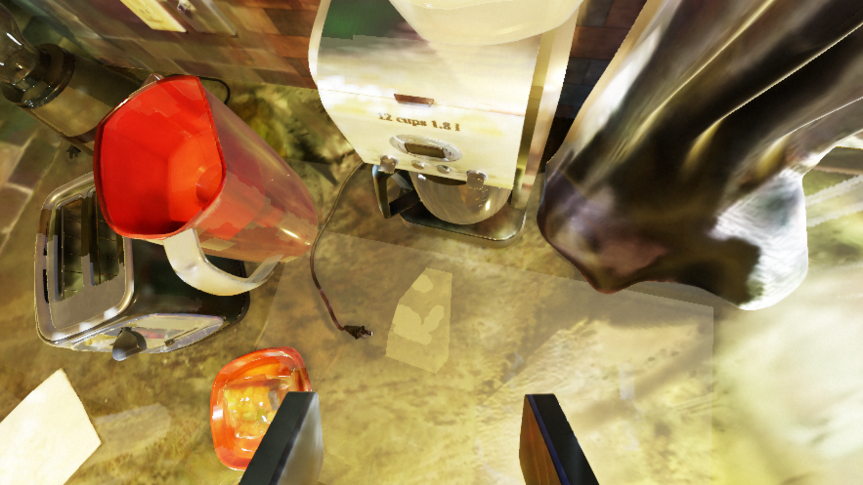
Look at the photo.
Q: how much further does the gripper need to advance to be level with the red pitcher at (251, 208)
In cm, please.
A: 32.5 cm
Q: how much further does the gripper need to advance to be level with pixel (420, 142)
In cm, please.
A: 21.4 cm
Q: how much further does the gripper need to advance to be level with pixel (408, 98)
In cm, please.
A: 18.2 cm
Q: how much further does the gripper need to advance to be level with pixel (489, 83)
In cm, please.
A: 16.5 cm
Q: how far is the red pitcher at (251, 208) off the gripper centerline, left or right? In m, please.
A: 0.204 m left
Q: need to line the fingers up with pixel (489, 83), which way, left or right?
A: Right
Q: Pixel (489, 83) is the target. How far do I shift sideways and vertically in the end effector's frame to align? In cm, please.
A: 4.1 cm right; 9.7 cm up
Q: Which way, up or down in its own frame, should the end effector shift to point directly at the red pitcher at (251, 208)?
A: Down
